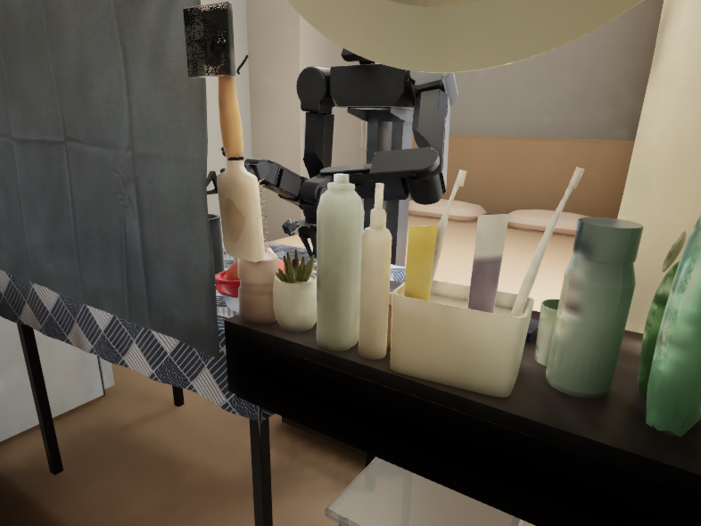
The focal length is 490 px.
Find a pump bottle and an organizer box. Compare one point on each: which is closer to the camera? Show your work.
Pump bottle: pixel (376, 296), depth ≈ 62.5 cm
Organizer box: pixel (489, 346), depth ≈ 55.5 cm
Compare the depths: 55.5 < 62.5
Closer: organizer box
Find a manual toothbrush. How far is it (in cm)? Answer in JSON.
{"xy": [517, 308], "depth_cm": 58.0}
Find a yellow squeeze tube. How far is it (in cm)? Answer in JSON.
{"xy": [421, 278], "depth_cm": 60.3}
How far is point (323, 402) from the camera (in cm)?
70.0
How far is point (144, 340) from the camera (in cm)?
104.2
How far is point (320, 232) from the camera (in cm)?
63.4
